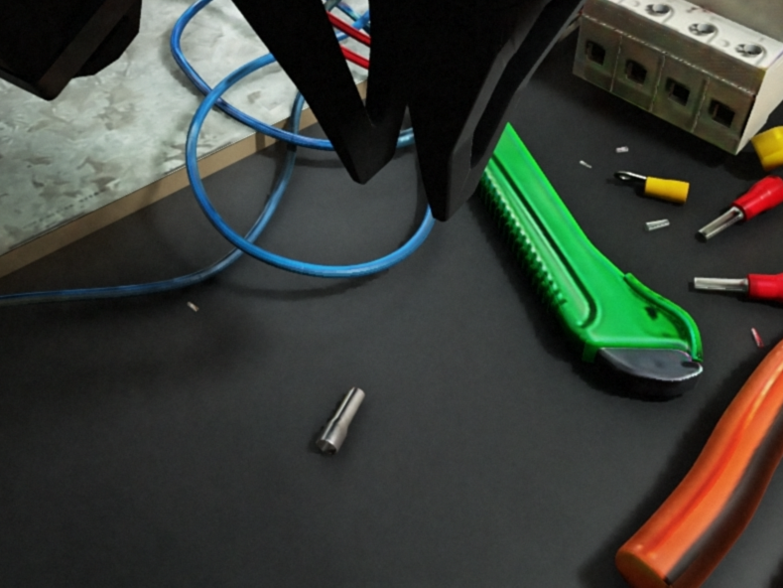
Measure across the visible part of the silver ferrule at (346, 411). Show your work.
Physical size ≈ 2.1 cm
Edges: (324, 451), (359, 388)
Size in the image = sqrt((359 - 324)^2 + (451 - 388)^2) = 72 px
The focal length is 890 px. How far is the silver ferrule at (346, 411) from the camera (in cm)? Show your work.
Distance from the camera = focal length * physical size / size in the image = 890 * 2.1 / 72 = 26.0 cm
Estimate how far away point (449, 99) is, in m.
0.159
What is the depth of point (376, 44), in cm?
20.8
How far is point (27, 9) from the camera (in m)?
0.086
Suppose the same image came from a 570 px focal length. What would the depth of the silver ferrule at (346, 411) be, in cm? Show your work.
Distance from the camera = focal length * physical size / size in the image = 570 * 2.1 / 72 = 16.6 cm
